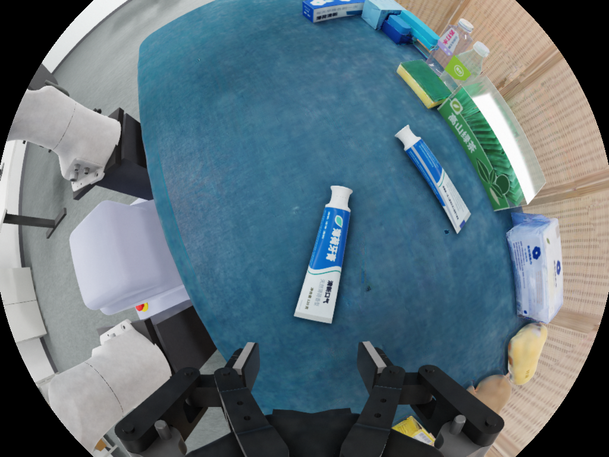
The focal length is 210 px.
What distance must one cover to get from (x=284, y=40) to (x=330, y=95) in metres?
0.204

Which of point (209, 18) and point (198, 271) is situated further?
point (209, 18)

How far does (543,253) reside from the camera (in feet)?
0.707

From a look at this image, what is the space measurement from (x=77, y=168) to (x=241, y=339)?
0.493 meters

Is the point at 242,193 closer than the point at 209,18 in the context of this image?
Yes

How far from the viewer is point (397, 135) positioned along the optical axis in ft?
1.001

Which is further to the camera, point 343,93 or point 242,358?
point 343,93

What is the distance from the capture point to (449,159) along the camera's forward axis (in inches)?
12.82

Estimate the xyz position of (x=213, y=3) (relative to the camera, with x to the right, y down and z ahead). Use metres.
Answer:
(-0.295, -0.731, 0.372)

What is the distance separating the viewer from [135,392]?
0.640ft

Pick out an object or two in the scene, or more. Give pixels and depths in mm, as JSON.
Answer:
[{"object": "green tea box", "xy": [468, 104], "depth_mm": 253}, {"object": "dark blue block", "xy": [396, 30], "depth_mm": 310}, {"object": "toothpaste tube", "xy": [329, 246], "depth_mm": 288}]

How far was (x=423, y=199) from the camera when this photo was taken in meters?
0.321

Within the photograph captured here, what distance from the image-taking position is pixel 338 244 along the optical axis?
0.946ft

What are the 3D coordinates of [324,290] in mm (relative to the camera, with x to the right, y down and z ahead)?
(28, 88, 296)

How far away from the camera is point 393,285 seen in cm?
31.3

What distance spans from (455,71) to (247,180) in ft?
1.498

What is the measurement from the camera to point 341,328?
0.309 metres

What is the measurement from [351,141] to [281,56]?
24.9 cm
